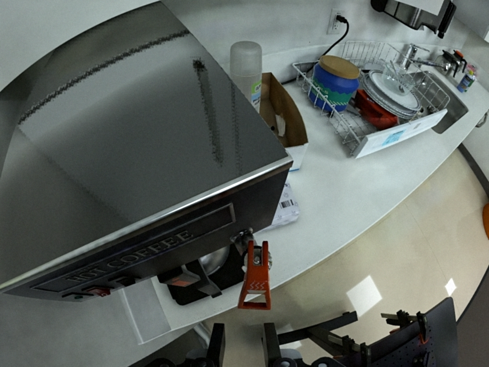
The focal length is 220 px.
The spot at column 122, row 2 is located 33 cm from the end effector's fingertips.
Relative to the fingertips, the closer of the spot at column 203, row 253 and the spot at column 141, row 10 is the spot at column 203, row 253.
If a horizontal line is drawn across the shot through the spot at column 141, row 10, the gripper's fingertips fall below it.
